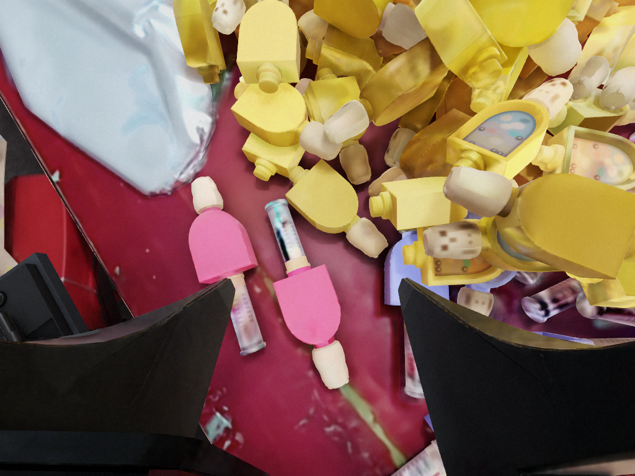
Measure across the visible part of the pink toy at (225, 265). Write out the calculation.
Physical span: about 17.0 cm
Opposite edges: (197, 178), (254, 351)
Span in pixels = sqrt((254 - 197)^2 + (351 - 178)^2) = 182 px
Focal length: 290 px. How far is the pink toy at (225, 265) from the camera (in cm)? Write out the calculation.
Distance = focal length * physical span / span in pixels = 290 * 17.0 / 182 = 27.1 cm
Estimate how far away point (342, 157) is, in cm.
27.4
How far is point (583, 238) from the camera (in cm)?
16.1
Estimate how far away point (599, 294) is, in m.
0.208
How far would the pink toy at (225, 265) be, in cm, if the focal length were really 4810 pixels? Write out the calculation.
Distance = focal length * physical span / span in pixels = 4810 * 17.0 / 182 = 449.3 cm
